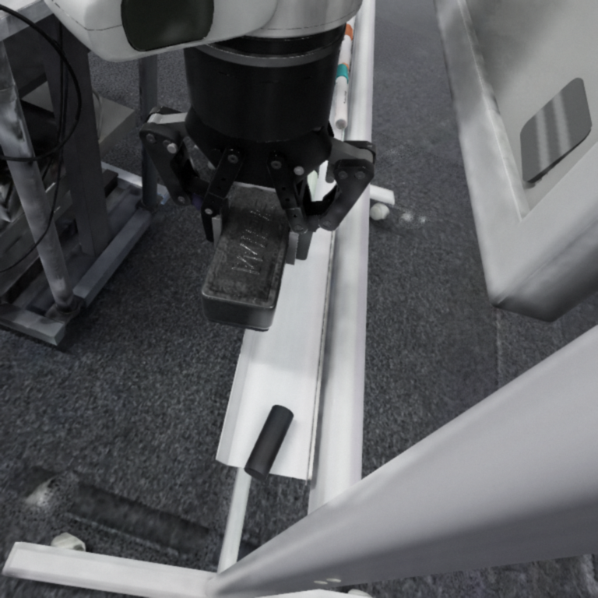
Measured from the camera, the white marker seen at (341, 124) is 21.3 inches away.
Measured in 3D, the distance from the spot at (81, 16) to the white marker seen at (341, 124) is 17.6 inches.
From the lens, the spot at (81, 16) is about 5.2 inches away.
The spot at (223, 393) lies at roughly 44.2 inches from the camera.
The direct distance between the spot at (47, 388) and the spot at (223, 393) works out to 16.2 inches.
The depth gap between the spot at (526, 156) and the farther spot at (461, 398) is 46.0 inches.
